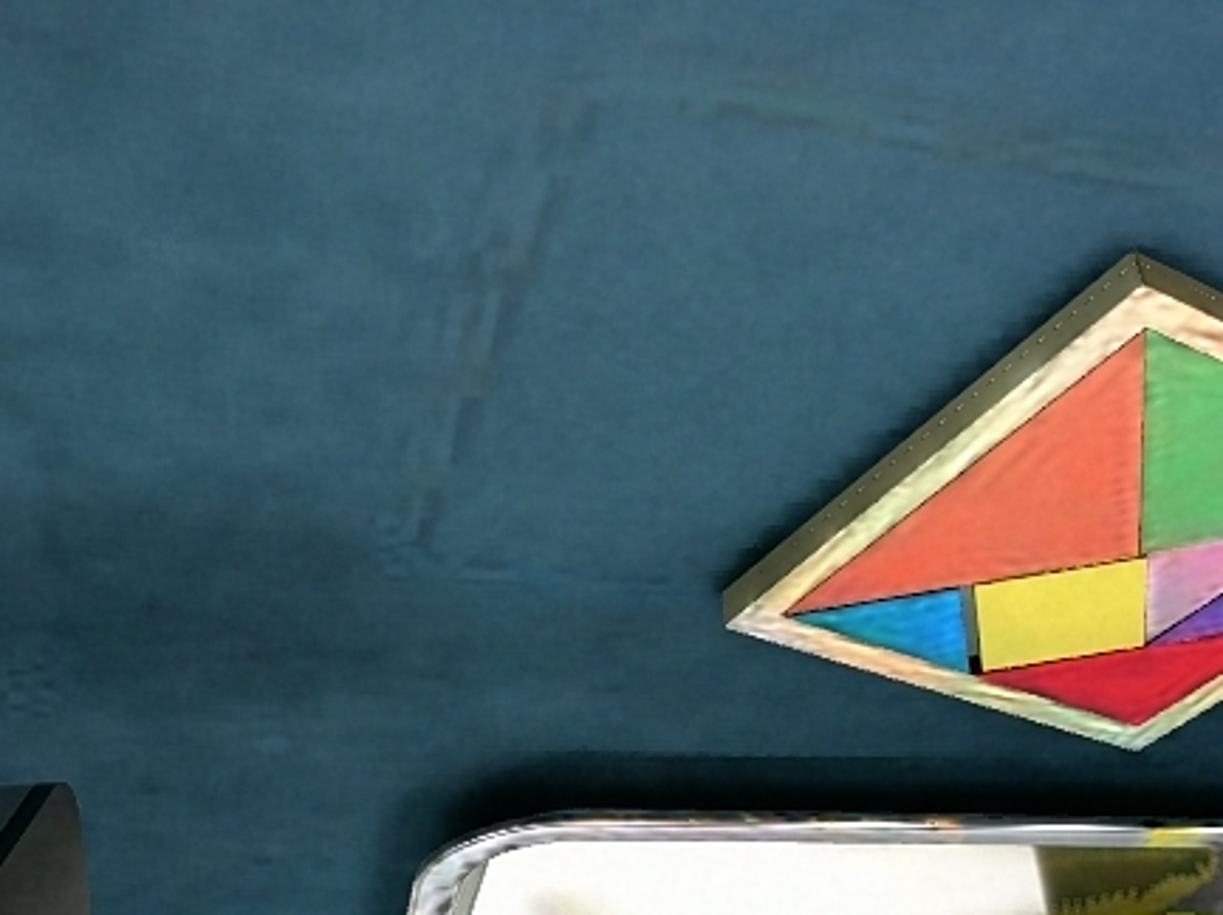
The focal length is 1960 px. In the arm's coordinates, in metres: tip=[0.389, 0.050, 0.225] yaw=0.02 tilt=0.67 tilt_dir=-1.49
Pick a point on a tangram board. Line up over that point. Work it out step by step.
Tangram board: at (899, 484)
Where the gripper would land: above the image
Offset right in the image ≈ 0.054 m
Offset up in the image ≈ -0.158 m
Image right, in the arm's axes = (cos(yaw), sin(yaw)) = (cos(0.02), sin(0.02)) = (1.000, 0.020)
Image up, in the arm's axes = (-sin(yaw), cos(yaw)) = (-0.020, 1.000)
Move = offset right × image right + offset up × image up = 0.054 × (1.000, 0.020) + (-0.158) × (-0.020, 1.000) = (0.057, -0.157) m
New position = tip + move = (0.389, 0.050) + (0.057, -0.157) = (0.446, -0.107) m
Distance to move = √(0.057² + (-0.157)²) = 0.167 m
Lined up to begin with (within 0.02 m)? 0.167 ≥ 0.02, so no
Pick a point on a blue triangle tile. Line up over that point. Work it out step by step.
Blue triangle tile: at (933, 628)
Where the gripper would land: above the image
Offset right in the image ≈ 0.066 m
Offset up in the image ≈ -0.210 m
Image right, in the arm's axes = (cos(yaw), sin(yaw)) = (cos(0.02), sin(0.02)) = (1.000, 0.020)
Image up, in the arm's axes = (-sin(yaw), cos(yaw)) = (-0.020, 1.000)
Move = offset right × image right + offset up × image up = 0.066 × (1.000, 0.020) + (-0.210) × (-0.020, 1.000) = (0.070, -0.209) m
New position = tip + move = (0.389, 0.050) + (0.070, -0.209) = (0.459, -0.159) m
Distance to move = √(0.070² + (-0.209)²) = 0.220 m
Lined up to begin with (within 0.02 m)? 0.220 ≥ 0.02, so no
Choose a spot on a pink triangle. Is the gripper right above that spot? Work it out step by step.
Pink triangle: at (1179, 580)
Where the gripper would land: above the image
Offset right in the image ≈ 0.115 m
Offset up in the image ≈ -0.198 m
Image right, in the arm's axes = (cos(yaw), sin(yaw)) = (cos(0.02), sin(0.02)) = (1.000, 0.020)
Image up, in the arm's axes = (-sin(yaw), cos(yaw)) = (-0.020, 1.000)
Move = offset right × image right + offset up × image up = 0.115 × (1.000, 0.020) + (-0.198) × (-0.020, 1.000) = (0.119, -0.196) m
New position = tip + move = (0.389, 0.050) + (0.119, -0.196) = (0.508, -0.146) m
Distance to move = √(0.119² + (-0.196)²) = 0.229 m
Lined up (within 0.02 m)? 0.229 ≥ 0.02, so no
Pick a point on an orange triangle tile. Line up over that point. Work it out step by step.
Orange triangle tile: at (1035, 489)
Where the gripper would land: above the image
Offset right in the image ≈ 0.080 m
Offset up in the image ≈ -0.163 m
Image right, in the arm's axes = (cos(yaw), sin(yaw)) = (cos(0.02), sin(0.02)) = (1.000, 0.020)
Image up, in the arm's axes = (-sin(yaw), cos(yaw)) = (-0.020, 1.000)
Move = offset right × image right + offset up × image up = 0.080 × (1.000, 0.020) + (-0.163) × (-0.020, 1.000) = (0.083, -0.161) m
New position = tip + move = (0.389, 0.050) + (0.083, -0.161) = (0.472, -0.111) m
Distance to move = √(0.083² + (-0.161)²) = 0.181 m
Lined up to begin with (within 0.02 m)? 0.181 ≥ 0.02, so no
